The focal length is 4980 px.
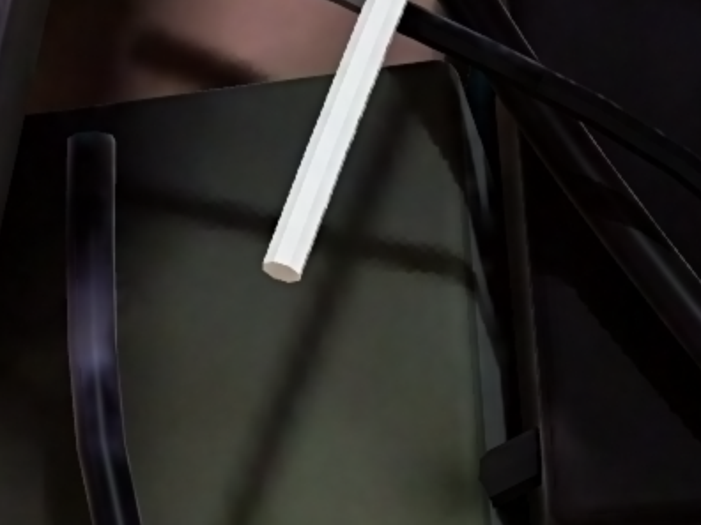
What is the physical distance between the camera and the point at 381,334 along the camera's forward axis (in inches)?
24.96

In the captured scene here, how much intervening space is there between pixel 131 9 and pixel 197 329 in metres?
0.090

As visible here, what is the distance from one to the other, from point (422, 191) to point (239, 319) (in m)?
0.029

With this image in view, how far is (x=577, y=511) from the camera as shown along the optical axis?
2.008ft

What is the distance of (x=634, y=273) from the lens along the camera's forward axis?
60.6cm

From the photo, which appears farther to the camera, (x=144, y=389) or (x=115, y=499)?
(x=144, y=389)

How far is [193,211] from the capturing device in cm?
64.7

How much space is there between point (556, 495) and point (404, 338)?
1.31 inches

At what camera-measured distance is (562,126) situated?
2.004 ft

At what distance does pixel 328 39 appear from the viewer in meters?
0.714

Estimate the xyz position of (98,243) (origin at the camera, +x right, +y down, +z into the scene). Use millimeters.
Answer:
(-30, -2, 602)

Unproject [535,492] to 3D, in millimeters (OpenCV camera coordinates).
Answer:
(24, 30, 644)

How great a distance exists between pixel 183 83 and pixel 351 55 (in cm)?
17.4

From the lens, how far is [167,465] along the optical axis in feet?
2.070

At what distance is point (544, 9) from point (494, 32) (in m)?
0.027

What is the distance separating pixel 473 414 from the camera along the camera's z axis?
0.627 metres

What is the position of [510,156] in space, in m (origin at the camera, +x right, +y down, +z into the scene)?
(0.021, -0.014, 0.658)

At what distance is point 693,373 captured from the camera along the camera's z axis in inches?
24.37

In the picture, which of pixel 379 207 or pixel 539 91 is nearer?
pixel 539 91

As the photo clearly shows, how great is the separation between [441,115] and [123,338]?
5.1 centimetres
